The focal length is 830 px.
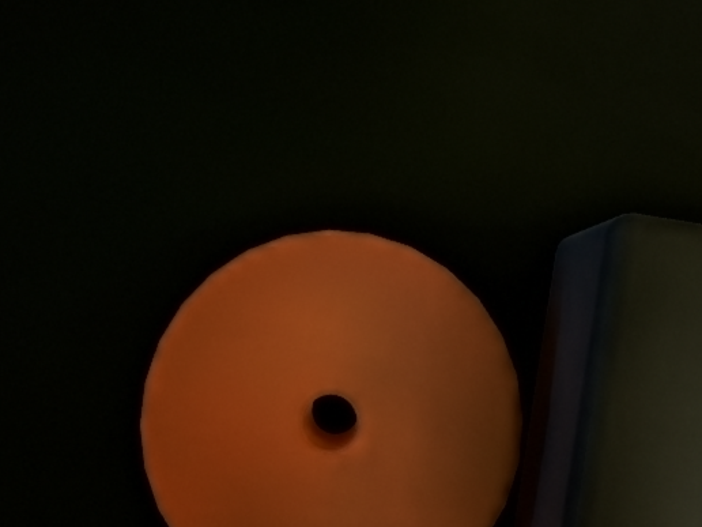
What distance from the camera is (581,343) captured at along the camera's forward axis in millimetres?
70

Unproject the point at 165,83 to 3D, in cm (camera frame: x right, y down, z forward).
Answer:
(-2.1, -2.0, 9.2)

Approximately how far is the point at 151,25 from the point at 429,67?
3.1 cm

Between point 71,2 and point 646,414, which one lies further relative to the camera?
point 71,2

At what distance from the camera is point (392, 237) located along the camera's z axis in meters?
0.090

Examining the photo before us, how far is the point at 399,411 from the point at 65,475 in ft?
0.126

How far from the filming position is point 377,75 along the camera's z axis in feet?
0.299

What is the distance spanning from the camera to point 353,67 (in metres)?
0.091

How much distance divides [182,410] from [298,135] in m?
0.032

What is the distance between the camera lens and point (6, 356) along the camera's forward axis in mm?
90

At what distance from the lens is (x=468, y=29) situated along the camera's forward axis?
0.299ft

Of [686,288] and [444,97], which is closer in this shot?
[686,288]

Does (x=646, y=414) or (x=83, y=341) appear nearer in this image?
(x=646, y=414)

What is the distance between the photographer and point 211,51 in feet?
0.301

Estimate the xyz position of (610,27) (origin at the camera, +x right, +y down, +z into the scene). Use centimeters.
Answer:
(2.8, -2.6, 9.1)

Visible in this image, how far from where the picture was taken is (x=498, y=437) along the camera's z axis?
0.252 feet

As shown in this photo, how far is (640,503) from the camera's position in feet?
0.211

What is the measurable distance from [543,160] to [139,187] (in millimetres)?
44

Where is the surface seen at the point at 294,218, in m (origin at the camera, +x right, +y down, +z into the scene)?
(-0.006, -0.005, 0.090)

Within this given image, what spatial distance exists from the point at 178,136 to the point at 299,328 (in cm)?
2.8

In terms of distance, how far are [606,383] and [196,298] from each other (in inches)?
1.48
